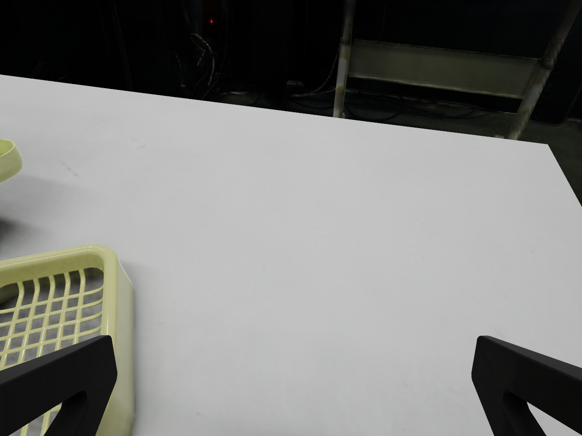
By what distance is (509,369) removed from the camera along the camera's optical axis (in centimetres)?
8.5

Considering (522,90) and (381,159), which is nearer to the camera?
(381,159)

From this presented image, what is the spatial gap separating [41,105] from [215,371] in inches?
16.83

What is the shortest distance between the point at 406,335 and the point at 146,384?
15.5 centimetres

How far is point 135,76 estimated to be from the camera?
5.187 feet

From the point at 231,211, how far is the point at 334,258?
0.10 metres

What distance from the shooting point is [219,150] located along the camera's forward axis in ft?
1.27

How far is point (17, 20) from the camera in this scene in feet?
4.67

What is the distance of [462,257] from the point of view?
0.28 m

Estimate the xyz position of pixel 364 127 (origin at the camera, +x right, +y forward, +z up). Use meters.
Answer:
(0.085, 0.430, 0.105)

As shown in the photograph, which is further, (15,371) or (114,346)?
(114,346)

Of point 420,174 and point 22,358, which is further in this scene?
point 420,174

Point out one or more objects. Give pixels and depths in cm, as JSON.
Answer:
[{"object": "light green soap dish", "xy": [35, 276], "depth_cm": 23.0}]

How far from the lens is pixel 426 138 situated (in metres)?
0.41

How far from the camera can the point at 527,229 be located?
11.98 inches

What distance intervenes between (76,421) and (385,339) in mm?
180

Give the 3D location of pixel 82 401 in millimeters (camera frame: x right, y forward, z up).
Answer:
(-50, 88, -44)

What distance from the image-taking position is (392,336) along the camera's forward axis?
22.9cm
